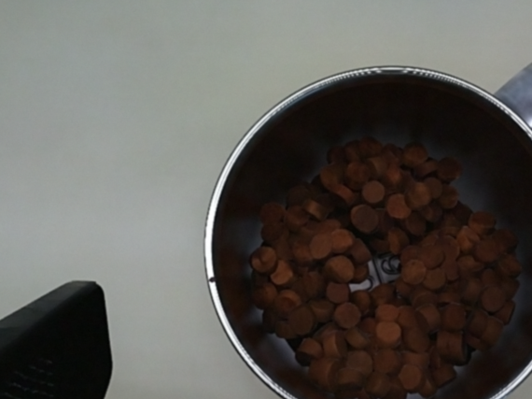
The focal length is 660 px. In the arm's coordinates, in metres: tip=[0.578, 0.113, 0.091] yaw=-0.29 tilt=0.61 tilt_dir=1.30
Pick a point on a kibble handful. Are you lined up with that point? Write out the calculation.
Kibble handful: pixel (309, 242)
Where the gripper would land if lowered vertically: (364, 332)
Gap right in the picture ≈ -0.016 m
Gap up in the picture ≈ 0.023 m
Picture right, in the arm's axes = (cos(yaw), sin(yaw)) = (cos(-0.29), sin(-0.29)) = (0.958, -0.286)
Picture up, in the arm's axes = (-sin(yaw), cos(yaw)) = (0.286, 0.958)
Move = gap right × picture right + gap up × picture up = -0.016 × (0.958, -0.286) + 0.023 × (0.286, 0.958) = (-0.009, 0.027) m
New position = tip + move = (0.578, 0.113) + (-0.009, 0.027) = (0.569, 0.140) m
Distance to move = √((-0.009)² + 0.027²) = 0.028 m
Lined up (within 0.02 m)? 0.028 ≥ 0.02, so no
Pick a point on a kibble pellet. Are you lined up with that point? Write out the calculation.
Kibble pellet: pixel (366, 219)
Where the gripper would land if lowered vertically: (364, 332)
Gap right in the picture ≈ -0.001 m
Gap up in the picture ≈ 0.030 m
Picture right, in the arm's axes = (cos(yaw), sin(yaw)) = (cos(-0.29), sin(-0.29)) = (0.958, -0.286)
Picture up, in the arm's axes = (-sin(yaw), cos(yaw)) = (0.286, 0.958)
Move = gap right × picture right + gap up × picture up = -0.001 × (0.958, -0.286) + 0.030 × (0.286, 0.958) = (0.008, 0.029) m
New position = tip + move = (0.578, 0.113) + (0.008, 0.029) = (0.586, 0.142) m
Distance to move = √(0.008² + 0.029²) = 0.030 m
Lined up (within 0.02 m)? 0.030 ≥ 0.02, so no
